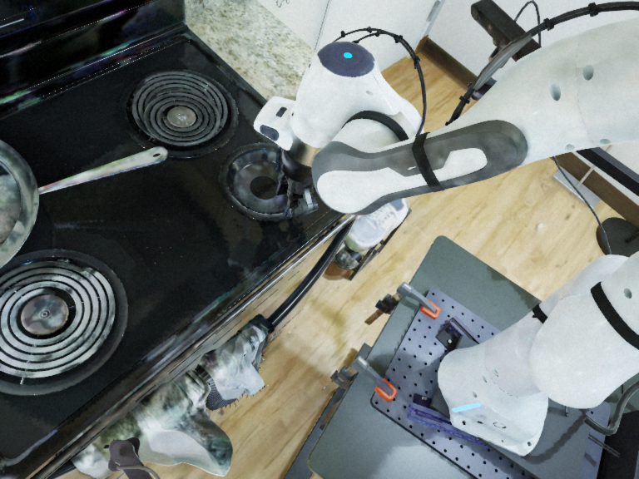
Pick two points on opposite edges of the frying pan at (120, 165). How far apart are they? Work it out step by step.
Physical size ≈ 20.9 cm
Edge pixels: (39, 194), (167, 151)
Size in the image = √((167 − 39)² + (194 − 151)²) = 135 px
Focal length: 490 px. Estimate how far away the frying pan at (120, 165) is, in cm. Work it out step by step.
Distance from the camera = focal length × physical size / size in the image = 490 × 20.9 / 135 = 75.9 cm
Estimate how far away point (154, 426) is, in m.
0.753
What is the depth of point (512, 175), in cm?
245.5
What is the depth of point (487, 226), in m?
2.253
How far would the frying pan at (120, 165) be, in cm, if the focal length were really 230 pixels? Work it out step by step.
Distance from the camera = focal length × physical size / size in the image = 230 × 20.9 / 135 = 35.6 cm
